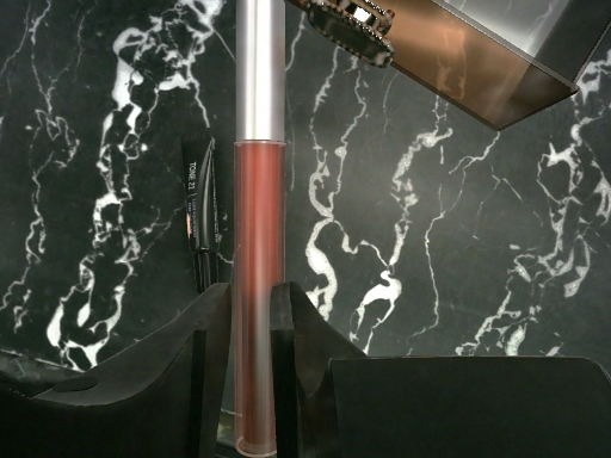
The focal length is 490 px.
From where this photo was taken, how far away is the small black tube @ x=203, y=167 (cm)? Answer in a sentence.
The small black tube @ x=203, y=167 lies at roughly 29.1 centimetres from the camera.
From the spot at x=489, y=251, how far is the small black tube @ x=203, y=167 (cm)? Answer in a sentence.
Between the spot at x=489, y=251 and the small black tube @ x=203, y=167, the distance is 18.6 centimetres.
Let me know the depth of the spot at x=360, y=39. Report lengths in cm. Answer in a sentence.
The picture puts the spot at x=360, y=39 at a depth of 19.0 centimetres.
How far is it from the spot at x=173, y=45 over to the spot at x=548, y=332 (cm)? Answer in a sentence.
The estimated distance from the spot at x=548, y=332 to the spot at x=173, y=45 is 29.8 centimetres.
Camera distance of the spot at x=173, y=45 (cm)? Answer in a sentence.
The depth of the spot at x=173, y=45 is 30.7 centimetres.
Depth of the spot at x=489, y=251 from the viewer (cm)? Answer in a sentence.
The spot at x=489, y=251 has a depth from the camera of 31.0 centimetres.
Find the distance between the spot at x=289, y=284 and the camera. Report lengths in cm. Answer in a sentence.
The picture puts the spot at x=289, y=284 at a depth of 14.3 centimetres.
